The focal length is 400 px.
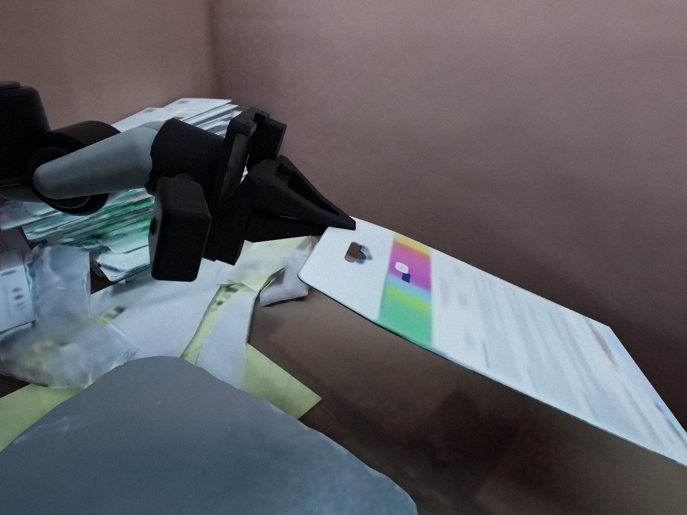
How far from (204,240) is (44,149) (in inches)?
5.72

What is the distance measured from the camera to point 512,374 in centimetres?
22.1

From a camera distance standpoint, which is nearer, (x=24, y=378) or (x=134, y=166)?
(x=134, y=166)

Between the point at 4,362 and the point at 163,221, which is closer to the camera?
the point at 163,221

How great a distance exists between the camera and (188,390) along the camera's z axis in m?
0.33

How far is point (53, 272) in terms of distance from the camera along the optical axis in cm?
40.1

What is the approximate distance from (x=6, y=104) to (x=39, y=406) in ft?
0.76

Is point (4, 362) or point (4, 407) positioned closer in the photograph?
point (4, 407)

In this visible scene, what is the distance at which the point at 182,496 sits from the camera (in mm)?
260

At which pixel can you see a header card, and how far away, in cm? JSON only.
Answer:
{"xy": [464, 295], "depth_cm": 28.1}

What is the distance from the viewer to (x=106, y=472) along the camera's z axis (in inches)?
10.66

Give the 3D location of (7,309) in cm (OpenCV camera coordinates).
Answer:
(-31.2, 4.8, 37.6)

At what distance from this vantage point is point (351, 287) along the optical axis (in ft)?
0.76

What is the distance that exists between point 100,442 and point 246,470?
10.9cm

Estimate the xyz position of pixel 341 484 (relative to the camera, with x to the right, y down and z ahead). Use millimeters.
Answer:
(-1, 152, 272)

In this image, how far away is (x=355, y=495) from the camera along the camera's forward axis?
10.46 inches

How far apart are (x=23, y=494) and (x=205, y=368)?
14.6 centimetres

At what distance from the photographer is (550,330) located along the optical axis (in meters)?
0.29
